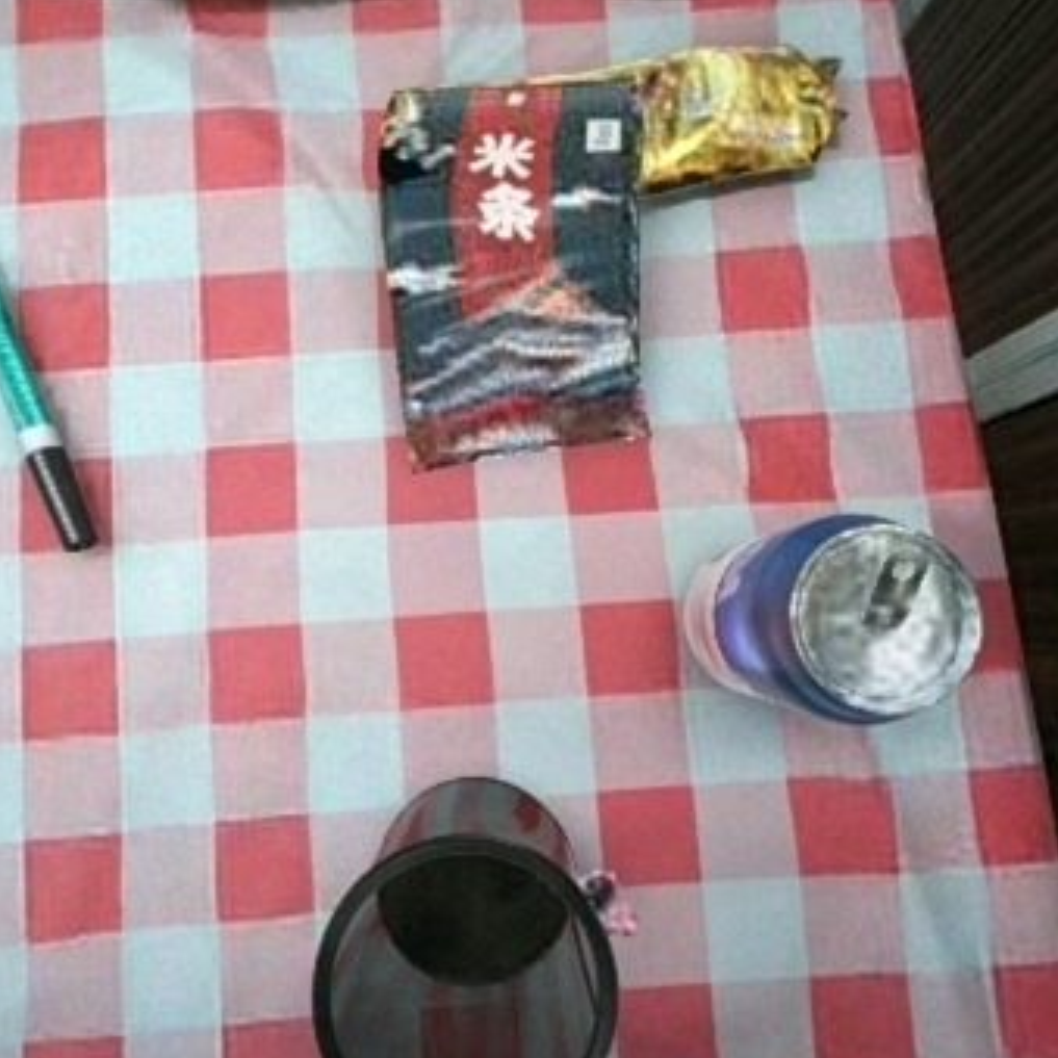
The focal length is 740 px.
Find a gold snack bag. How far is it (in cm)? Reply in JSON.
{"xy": [741, 98], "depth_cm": 32.3}
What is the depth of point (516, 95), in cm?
32.0
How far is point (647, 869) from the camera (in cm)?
31.2
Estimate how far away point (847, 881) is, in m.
0.312
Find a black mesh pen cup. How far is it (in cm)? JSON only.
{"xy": [507, 969], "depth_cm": 30.6}
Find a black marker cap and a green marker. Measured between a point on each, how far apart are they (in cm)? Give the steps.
Black marker cap: pixel (48, 479), depth ~ 31.3 cm
Green marker: pixel (14, 376), depth ~ 31.8 cm
Difference across the image ~ 4.8 cm
Depth difference = 31.8 - 31.3 = 0.5 cm
Straight-line distance = sqrt(difference across the image**2 + depth difference**2) = sqrt(4.8**2 + 0.5**2) = 4.8 cm
